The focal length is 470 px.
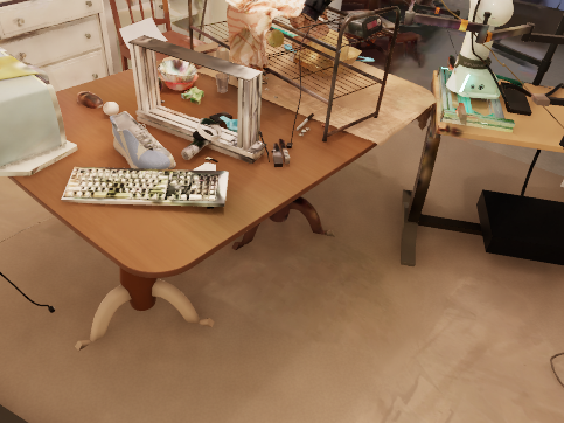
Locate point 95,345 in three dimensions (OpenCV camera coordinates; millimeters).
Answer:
(-733, 526, 1839)

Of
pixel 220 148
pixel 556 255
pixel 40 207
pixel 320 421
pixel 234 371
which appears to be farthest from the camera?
pixel 40 207

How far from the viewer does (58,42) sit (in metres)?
2.85

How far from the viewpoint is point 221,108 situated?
1.80 metres

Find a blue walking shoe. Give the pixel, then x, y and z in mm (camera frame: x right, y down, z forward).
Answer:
(131, 148), at (-450, -185, 1431)

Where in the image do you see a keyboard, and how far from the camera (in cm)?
[164, 181], 135.5 cm

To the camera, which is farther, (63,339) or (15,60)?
(63,339)

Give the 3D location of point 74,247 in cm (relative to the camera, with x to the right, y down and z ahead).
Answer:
(-98.5, 17.0, 224.8)

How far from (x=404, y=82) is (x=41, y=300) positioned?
182.5cm

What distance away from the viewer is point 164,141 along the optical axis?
1.59 m

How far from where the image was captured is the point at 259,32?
5.399ft

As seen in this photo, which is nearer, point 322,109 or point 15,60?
point 15,60

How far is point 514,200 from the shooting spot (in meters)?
2.48

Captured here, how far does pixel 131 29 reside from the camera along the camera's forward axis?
2921mm

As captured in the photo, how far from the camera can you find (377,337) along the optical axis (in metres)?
1.97

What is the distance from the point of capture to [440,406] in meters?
1.74

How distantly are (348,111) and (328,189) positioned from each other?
0.96m

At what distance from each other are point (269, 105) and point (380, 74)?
621mm

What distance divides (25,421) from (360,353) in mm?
1243
